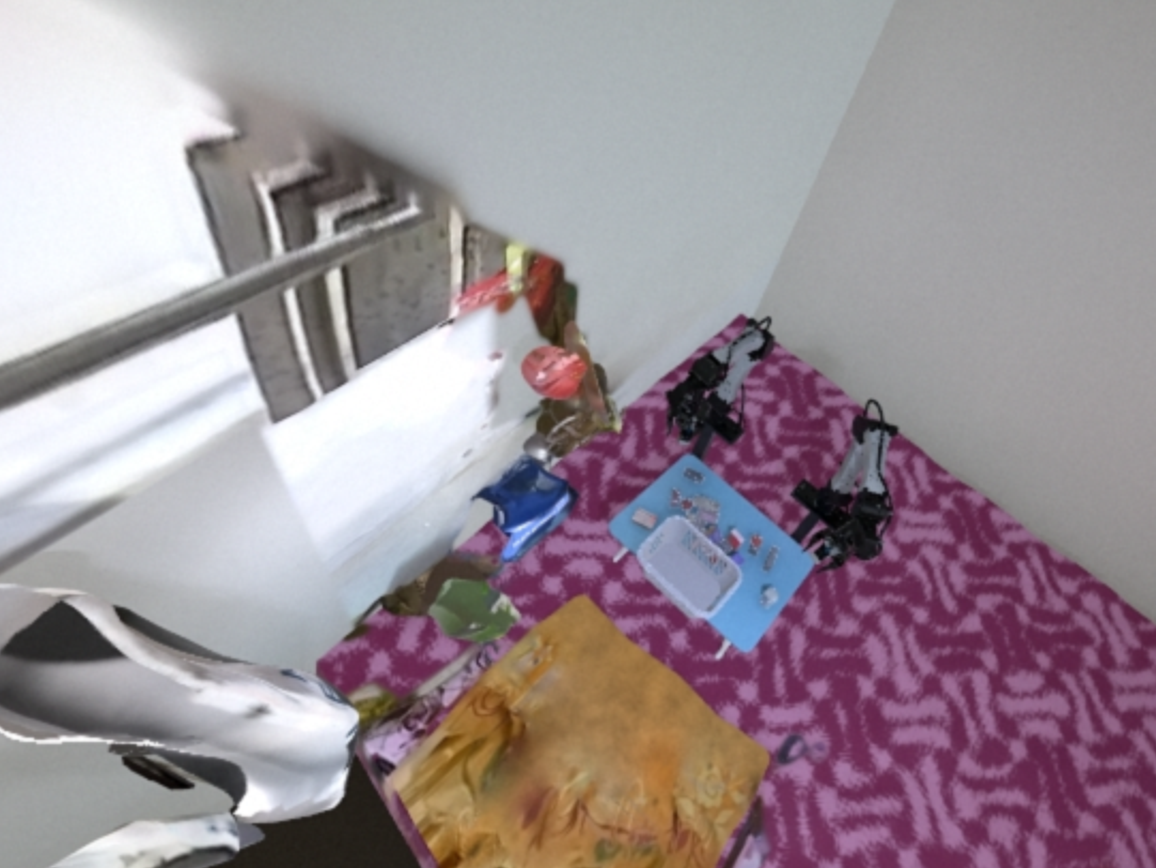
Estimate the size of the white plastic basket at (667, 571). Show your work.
Real size ≈ 28.8 cm
Edges: (652, 532), (724, 603)
Size in pixels = √((724 - 652)² + (603 - 532)²) = 101 px
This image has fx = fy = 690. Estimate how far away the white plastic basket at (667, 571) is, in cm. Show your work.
Depth = focal length · real size / size in pixels = 690 · 28.8 / 101 = 196.8 cm
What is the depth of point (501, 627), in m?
1.915
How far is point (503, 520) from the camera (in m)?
2.145
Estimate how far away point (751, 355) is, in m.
2.104
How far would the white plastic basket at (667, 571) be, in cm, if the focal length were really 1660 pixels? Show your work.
Depth = focal length · real size / size in pixels = 1660 · 28.8 / 101 = 473.3 cm
